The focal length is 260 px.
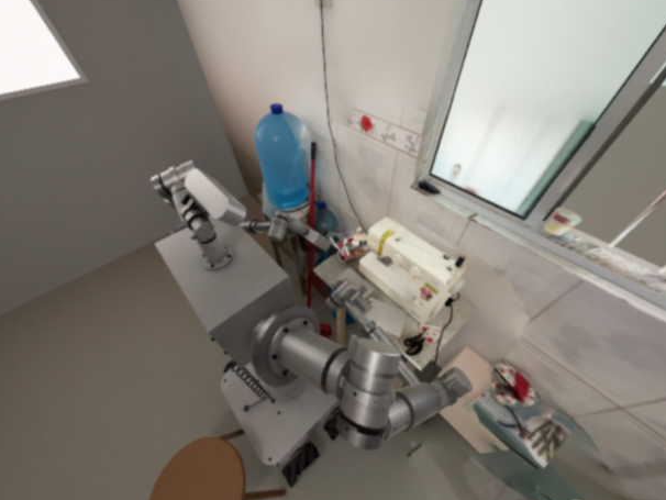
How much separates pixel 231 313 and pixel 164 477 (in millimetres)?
972

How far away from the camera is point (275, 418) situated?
1.222m

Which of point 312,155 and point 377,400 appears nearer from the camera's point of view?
point 377,400

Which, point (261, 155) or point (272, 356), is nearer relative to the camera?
point (272, 356)

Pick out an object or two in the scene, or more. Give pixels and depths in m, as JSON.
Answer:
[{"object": "round stool", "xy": [217, 470], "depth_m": 0.971}, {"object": "large water jug", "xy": [281, 132], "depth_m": 1.168}, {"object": "red print fabric pouch", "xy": [515, 391], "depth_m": 1.027}, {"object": "white sewing machine", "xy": [403, 273], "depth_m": 1.100}]

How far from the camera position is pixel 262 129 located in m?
1.178

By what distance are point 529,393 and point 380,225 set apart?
87.2cm

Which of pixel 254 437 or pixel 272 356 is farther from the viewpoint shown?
pixel 254 437

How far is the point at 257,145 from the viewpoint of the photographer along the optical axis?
1221 mm

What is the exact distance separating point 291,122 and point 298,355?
1074 millimetres

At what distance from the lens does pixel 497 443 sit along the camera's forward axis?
1169mm

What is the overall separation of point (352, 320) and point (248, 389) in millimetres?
762

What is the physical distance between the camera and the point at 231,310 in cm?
48.6

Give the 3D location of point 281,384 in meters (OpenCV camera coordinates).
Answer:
(-0.105, 0.272, 0.528)

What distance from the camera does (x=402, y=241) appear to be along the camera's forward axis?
95.1cm

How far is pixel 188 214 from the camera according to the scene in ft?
1.532

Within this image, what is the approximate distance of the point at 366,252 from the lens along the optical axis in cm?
123.1

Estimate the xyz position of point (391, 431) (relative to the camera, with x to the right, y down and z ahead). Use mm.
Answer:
(95, 295, 425)
